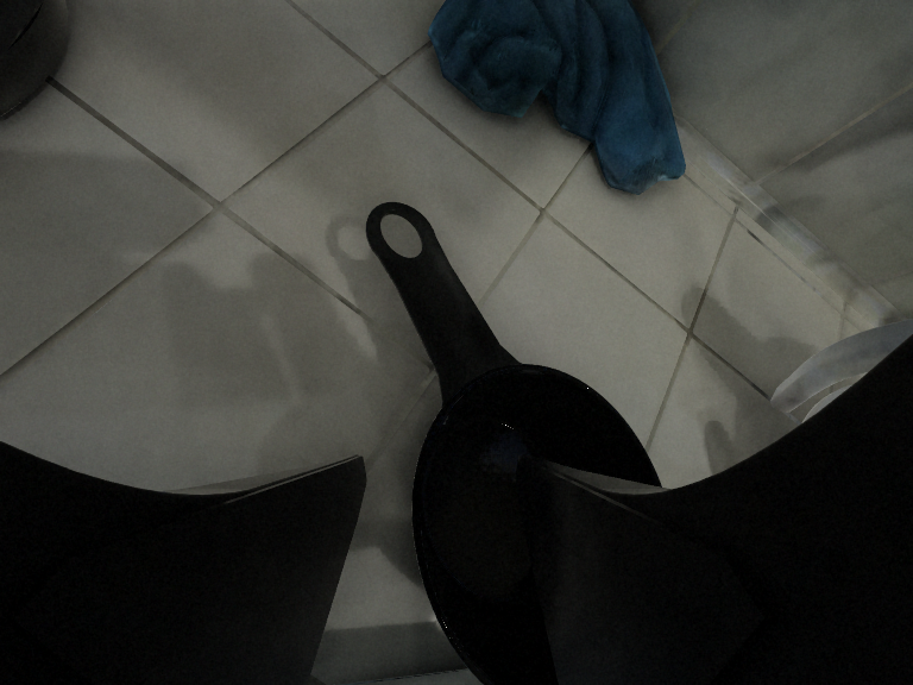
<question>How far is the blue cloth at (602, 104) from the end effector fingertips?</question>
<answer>23.2 cm</answer>
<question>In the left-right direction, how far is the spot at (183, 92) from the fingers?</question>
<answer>11.4 cm to the left</answer>
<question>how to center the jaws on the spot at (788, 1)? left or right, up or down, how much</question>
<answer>17.7 cm to the right and 14.3 cm up</answer>
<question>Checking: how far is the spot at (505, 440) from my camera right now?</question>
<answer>17.0 cm</answer>
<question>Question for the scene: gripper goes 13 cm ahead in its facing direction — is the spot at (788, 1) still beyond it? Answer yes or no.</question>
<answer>yes</answer>
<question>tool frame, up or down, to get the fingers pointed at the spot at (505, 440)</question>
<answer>down</answer>
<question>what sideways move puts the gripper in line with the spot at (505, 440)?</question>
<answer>2.6 cm to the right</answer>
